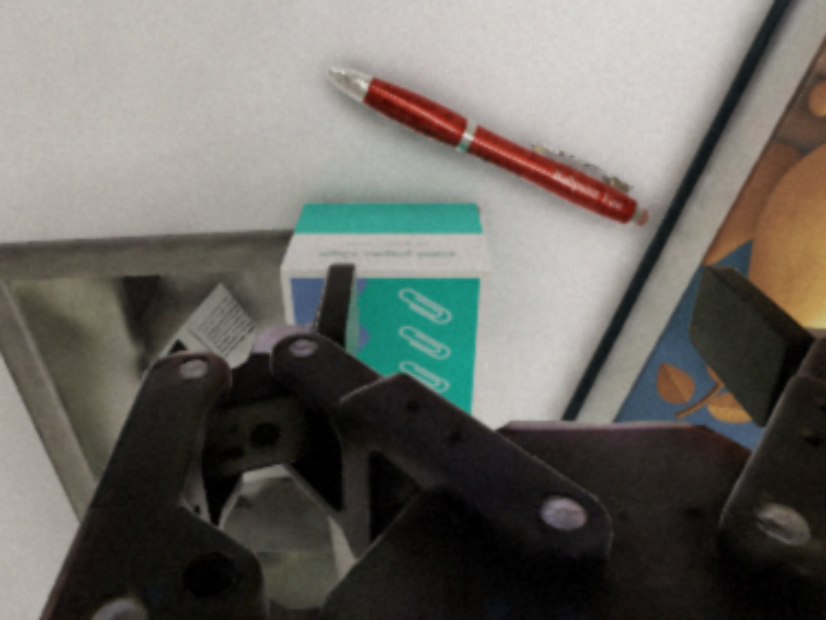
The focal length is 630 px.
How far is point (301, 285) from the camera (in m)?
0.21
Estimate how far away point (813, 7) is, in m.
0.21
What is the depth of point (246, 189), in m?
0.26
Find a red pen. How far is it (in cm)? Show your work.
Pixel: (454, 128)
Opposite edges: (328, 68), (650, 215)
Apparent size = sqrt((650 - 328)**2 + (215 - 68)**2) = 354 px
Physical size ~ 13.6 cm
Distance from the camera = focal length * physical size / apparent size = 630 * 13.6 / 354 = 24.2 cm
